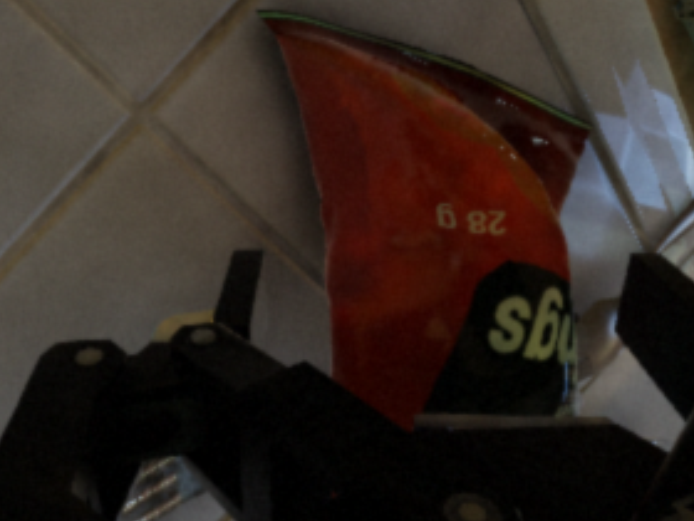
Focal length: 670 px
Tell me the distance from the camera to the red bag seen at (x=417, y=150). Measure in cm. Tell me briefly.
Its depth is about 15.7 centimeters.
What's the front-to-back distance from the point at (x=187, y=435) to the point at (x=316, y=192), relative to the camera? Measure in cm. Tell me briefly.
7.9 centimeters behind.
Please tell me whether the point at (x=159, y=264) or the point at (x=63, y=18) is farther from the camera. Tell me briefly.
I think the point at (x=159, y=264).
